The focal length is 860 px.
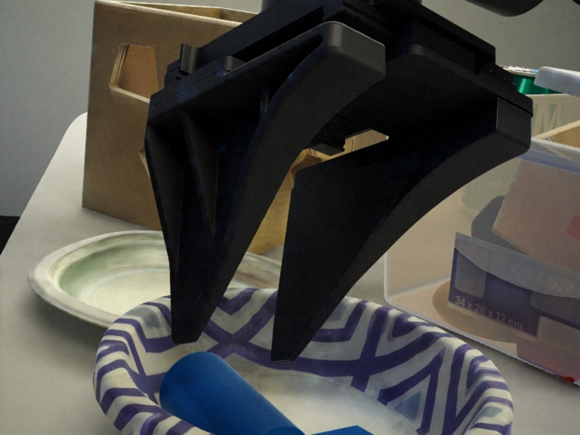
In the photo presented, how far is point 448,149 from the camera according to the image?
284 mm

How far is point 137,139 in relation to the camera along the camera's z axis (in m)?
0.561

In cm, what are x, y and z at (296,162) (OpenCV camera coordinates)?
(0.4, -3.6, 56.0)

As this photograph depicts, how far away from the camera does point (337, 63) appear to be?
234mm

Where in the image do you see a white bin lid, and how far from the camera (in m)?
(570, 78), 0.533 m

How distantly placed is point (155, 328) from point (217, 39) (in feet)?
0.380

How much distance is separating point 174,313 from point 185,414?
36 millimetres

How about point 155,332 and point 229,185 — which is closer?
point 229,185

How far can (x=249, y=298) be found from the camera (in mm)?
372

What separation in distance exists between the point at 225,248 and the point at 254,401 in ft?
0.180

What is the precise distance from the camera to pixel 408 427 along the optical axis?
0.340 meters

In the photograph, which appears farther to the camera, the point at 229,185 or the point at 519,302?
the point at 519,302

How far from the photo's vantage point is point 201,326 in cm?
28.7

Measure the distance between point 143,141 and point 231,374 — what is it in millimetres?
280

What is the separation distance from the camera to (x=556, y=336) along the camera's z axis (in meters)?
0.410

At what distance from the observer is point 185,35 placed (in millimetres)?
527

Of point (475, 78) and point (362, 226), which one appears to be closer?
point (475, 78)

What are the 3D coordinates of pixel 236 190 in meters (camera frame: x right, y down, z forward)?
(-0.017, -0.008, 0.268)
